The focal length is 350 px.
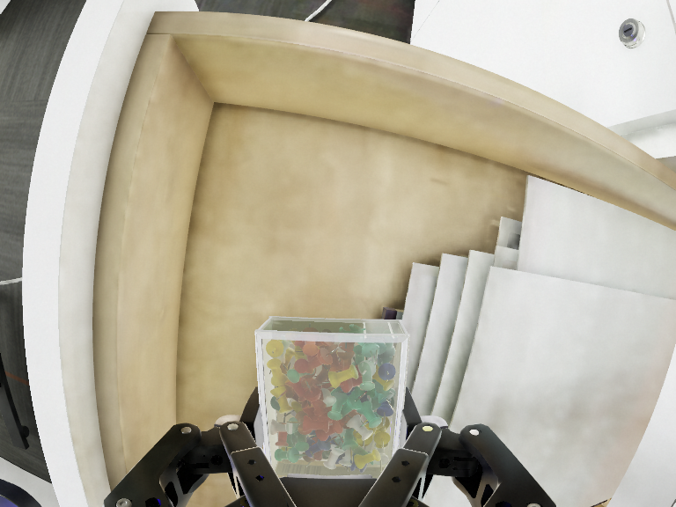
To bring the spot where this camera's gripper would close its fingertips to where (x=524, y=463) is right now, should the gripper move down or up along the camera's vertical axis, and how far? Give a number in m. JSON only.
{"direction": "down", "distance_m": 0.079}

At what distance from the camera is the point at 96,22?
0.079 meters

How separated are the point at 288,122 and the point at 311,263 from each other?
0.085m

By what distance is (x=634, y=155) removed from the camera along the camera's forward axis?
5.28 inches

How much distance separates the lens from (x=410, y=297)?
196 millimetres

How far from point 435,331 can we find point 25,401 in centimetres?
144.5

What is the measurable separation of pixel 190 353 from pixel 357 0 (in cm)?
108.3

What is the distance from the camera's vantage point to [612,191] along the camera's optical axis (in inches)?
7.64

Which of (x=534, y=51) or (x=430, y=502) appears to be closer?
(x=430, y=502)

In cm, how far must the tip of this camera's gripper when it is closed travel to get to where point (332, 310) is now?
5.3

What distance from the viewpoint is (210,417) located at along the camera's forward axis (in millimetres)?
200

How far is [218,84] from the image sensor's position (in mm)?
157

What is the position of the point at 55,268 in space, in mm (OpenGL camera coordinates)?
(-91, -5, -85)

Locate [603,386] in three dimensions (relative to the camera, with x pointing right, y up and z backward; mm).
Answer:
(214, -108, -207)

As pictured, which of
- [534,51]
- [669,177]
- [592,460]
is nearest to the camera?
[669,177]

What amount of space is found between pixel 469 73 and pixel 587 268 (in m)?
0.166

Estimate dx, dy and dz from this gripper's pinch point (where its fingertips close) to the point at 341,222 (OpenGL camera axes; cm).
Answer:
(0.5, 9.8, -2.3)

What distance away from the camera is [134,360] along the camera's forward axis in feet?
0.423

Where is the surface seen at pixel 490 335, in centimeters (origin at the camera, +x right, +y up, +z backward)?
(9.1, -4.9, -18.8)

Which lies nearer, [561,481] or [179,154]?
[179,154]

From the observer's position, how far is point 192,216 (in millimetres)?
191

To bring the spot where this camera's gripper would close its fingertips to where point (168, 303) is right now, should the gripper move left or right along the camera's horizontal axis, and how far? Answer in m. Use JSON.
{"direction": "left", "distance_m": 0.089}

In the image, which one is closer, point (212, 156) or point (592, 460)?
point (212, 156)

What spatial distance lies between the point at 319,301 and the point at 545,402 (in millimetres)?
176

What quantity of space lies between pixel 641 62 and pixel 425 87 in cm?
18.7

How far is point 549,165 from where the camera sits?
18.7cm

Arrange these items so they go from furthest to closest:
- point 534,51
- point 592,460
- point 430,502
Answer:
point 534,51 > point 592,460 > point 430,502
